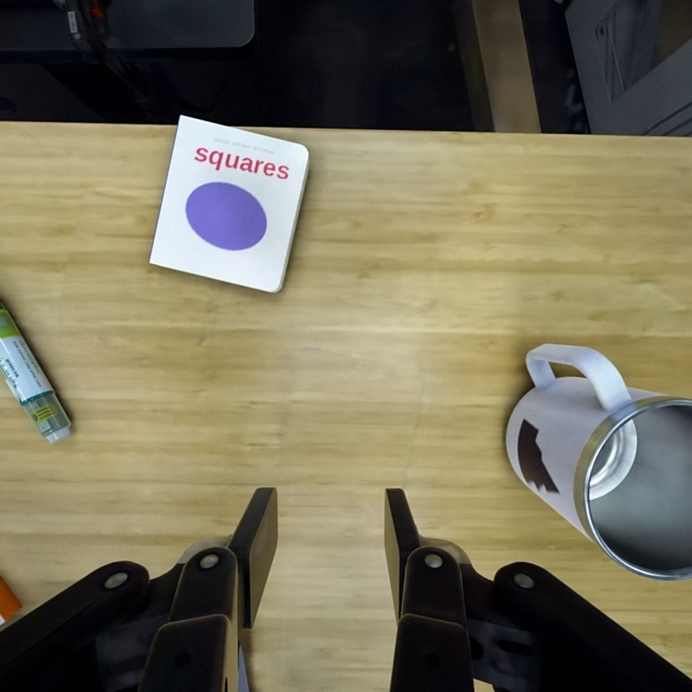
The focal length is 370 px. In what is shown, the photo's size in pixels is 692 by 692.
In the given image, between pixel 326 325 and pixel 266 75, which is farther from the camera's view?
pixel 266 75

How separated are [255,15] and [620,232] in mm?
444

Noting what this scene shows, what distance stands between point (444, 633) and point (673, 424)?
23.0 cm

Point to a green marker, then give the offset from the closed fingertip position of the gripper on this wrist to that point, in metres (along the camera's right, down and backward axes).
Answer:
(47, 422), offset (-0.195, -0.008, -0.114)

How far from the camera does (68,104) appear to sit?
3.644 feet

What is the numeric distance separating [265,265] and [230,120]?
3.667 ft

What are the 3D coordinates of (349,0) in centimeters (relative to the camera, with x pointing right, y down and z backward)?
(1.1, -103.5, -109.4)

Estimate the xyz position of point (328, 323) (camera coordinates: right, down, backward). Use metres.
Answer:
(-0.012, -0.016, -0.261)

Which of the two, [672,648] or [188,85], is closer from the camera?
[672,648]

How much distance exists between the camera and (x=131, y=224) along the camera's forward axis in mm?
258

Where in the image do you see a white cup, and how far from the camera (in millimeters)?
(612,497), 242 millimeters

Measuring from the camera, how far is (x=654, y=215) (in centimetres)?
25.8

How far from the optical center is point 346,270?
259mm

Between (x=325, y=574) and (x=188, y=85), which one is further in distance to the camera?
(x=188, y=85)

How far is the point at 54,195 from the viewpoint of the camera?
257 millimetres

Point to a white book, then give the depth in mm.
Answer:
(225, 192), 244 mm

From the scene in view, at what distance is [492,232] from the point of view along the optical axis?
25.8 centimetres

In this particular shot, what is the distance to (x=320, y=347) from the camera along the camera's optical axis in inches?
10.32

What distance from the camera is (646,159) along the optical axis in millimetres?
256

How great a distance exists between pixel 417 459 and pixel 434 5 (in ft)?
4.59
